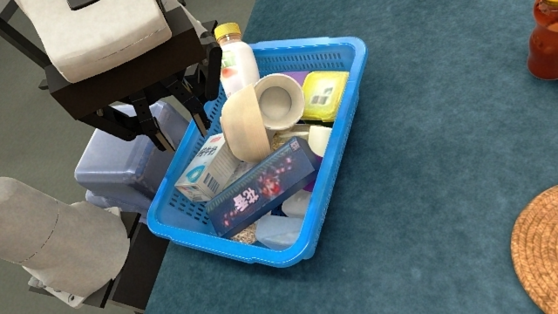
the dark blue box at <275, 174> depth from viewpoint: 20.5 in
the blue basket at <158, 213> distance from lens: 22.9 in
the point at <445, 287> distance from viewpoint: 18.5 in
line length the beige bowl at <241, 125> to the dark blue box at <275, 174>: 3.1 in
